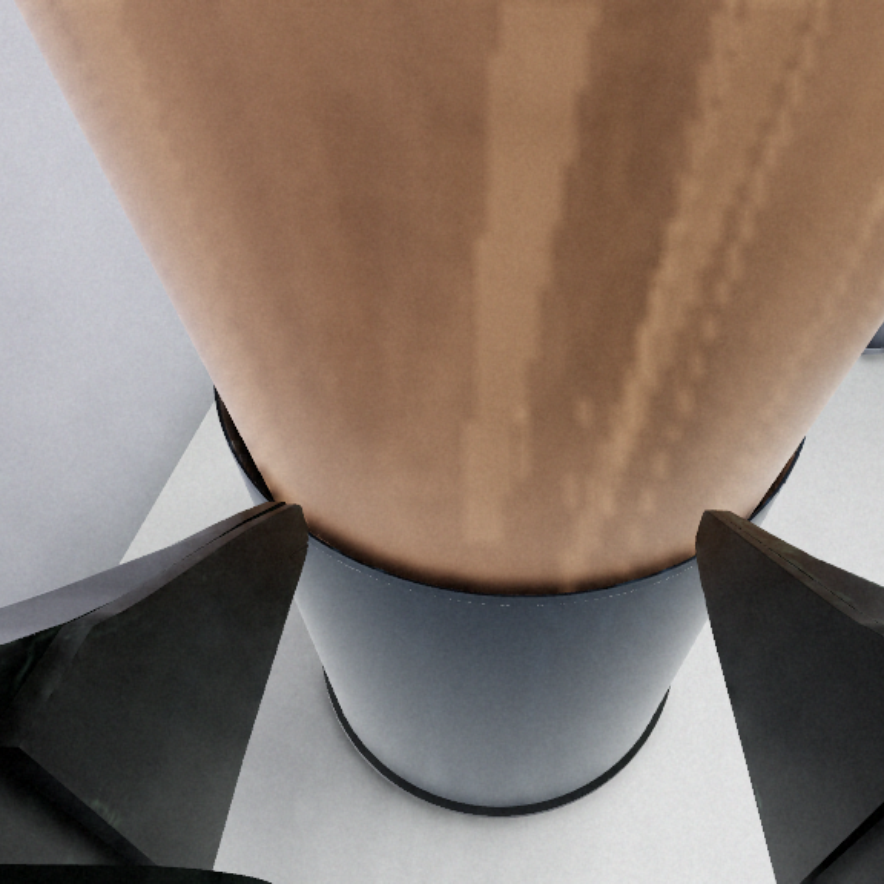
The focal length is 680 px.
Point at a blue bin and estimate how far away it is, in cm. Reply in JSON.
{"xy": [540, 731], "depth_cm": 28.7}
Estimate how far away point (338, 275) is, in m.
0.11
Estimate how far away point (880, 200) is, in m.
0.11
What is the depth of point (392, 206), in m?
0.10
